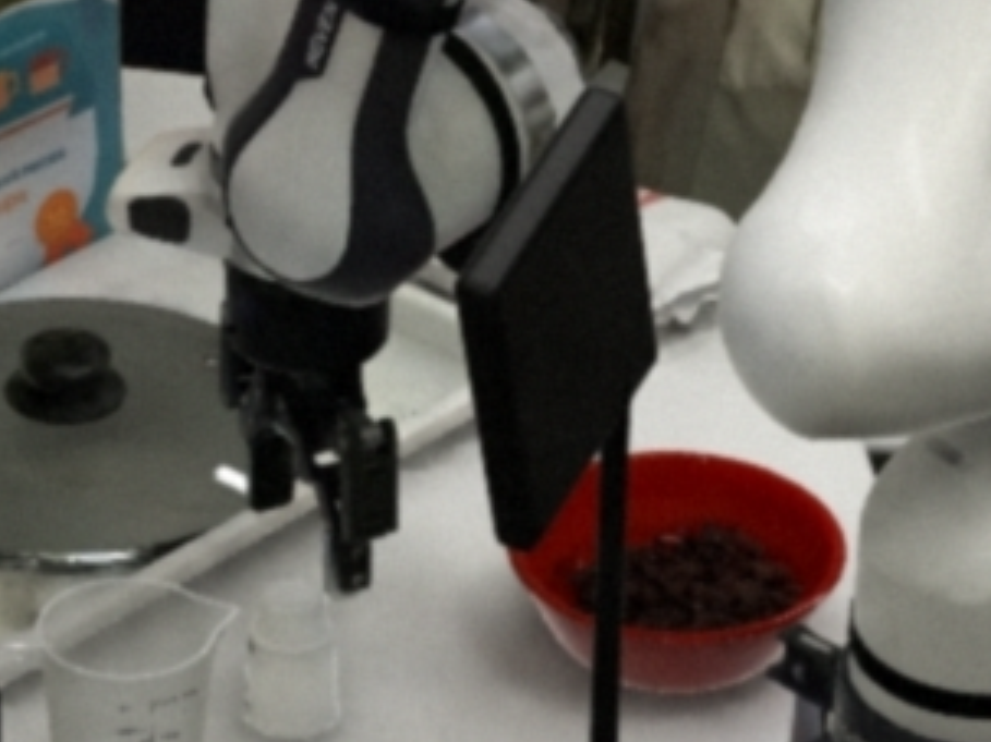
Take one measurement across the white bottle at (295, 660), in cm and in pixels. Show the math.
Actual size ≈ 4.0 cm
Edges: (249, 660), (336, 660)
Size in pixels = 336 - 249 = 87 px
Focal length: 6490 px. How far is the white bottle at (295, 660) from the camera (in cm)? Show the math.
Distance from the camera = focal length · actual size / size in pixels = 6490 · 4.0 / 87 = 298.4 cm
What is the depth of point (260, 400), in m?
2.983
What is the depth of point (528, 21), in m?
2.820
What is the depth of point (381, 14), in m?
2.687
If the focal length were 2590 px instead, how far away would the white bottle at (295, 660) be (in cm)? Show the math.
Distance from the camera = focal length · actual size / size in pixels = 2590 · 4.0 / 87 = 119.1 cm
